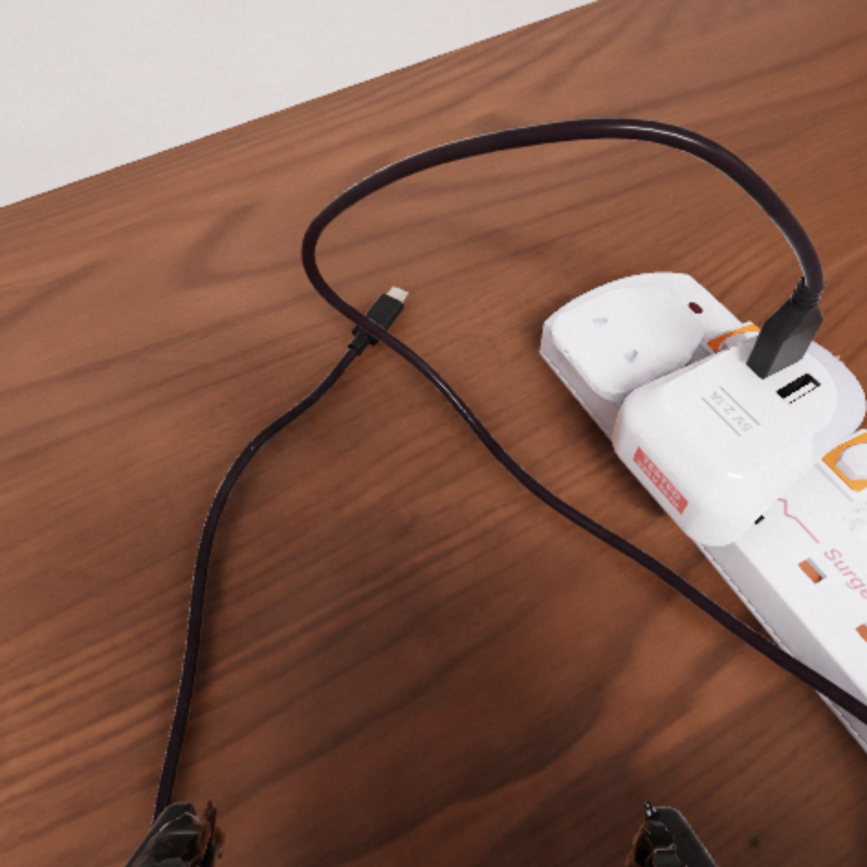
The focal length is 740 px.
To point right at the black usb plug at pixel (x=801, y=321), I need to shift 10.3 cm right and 2.5 cm up.
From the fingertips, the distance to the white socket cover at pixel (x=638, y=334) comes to 19.9 cm.
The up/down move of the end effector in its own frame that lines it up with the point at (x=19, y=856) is 11.4 cm down.
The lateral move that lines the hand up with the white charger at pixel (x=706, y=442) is 8.1 cm right.
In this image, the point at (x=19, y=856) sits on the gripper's left.
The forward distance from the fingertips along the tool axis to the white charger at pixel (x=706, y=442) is 11.5 cm.
